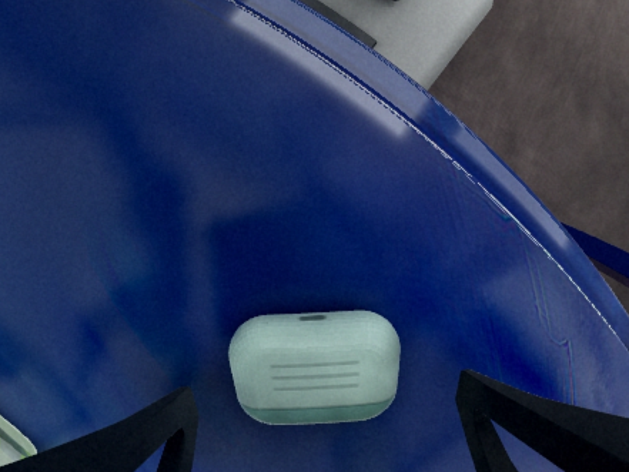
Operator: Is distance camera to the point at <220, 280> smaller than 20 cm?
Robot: Yes.
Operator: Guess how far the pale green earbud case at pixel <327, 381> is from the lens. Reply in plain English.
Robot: Looks like 11.2 cm.
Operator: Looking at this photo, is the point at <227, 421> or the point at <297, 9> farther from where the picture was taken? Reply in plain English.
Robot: The point at <227, 421> is farther.
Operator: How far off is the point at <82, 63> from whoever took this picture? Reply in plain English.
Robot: The depth is 9.9 cm.
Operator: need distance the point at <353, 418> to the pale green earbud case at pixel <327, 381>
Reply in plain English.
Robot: roughly 2.2 cm
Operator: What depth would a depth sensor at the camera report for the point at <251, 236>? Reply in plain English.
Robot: It's about 11.9 cm away.
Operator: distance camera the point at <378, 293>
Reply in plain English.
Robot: About 12.6 cm from the camera.
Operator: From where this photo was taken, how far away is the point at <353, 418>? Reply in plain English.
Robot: Maybe 11.8 cm.
